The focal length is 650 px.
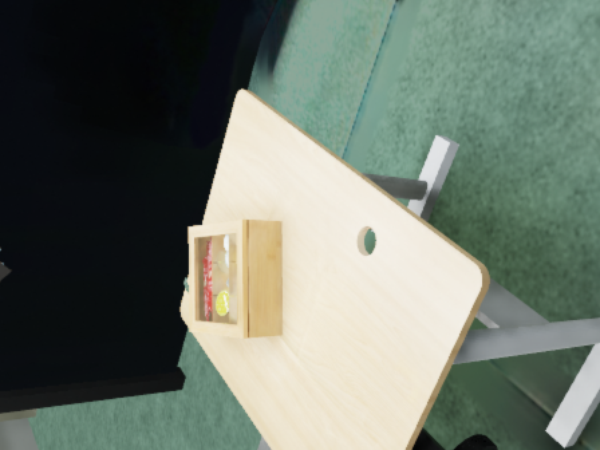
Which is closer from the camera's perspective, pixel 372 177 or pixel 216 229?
pixel 216 229

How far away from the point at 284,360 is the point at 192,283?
28.4cm

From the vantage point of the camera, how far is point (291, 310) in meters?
1.29

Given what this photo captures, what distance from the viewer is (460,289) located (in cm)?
93.4

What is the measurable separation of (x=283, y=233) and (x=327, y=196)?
159mm

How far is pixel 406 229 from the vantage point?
40.64 inches

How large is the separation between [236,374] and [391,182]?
67.4cm

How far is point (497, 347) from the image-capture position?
1086 mm

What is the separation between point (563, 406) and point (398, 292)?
694 millimetres

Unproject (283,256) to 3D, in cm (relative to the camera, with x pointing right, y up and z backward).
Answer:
(-3.2, -6.4, -131.9)

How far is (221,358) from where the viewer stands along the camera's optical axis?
4.961 feet

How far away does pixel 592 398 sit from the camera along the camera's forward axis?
139.6 cm

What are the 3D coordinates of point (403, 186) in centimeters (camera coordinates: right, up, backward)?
(28.9, 10.6, -180.3)

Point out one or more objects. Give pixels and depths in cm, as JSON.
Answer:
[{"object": "light wooden tea box", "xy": [228, 249], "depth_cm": 132.4}]

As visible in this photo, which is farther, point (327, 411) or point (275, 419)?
point (275, 419)

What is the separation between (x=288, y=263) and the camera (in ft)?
4.27

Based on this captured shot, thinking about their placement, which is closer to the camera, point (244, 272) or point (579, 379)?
point (244, 272)

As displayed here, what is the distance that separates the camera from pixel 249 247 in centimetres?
127.9
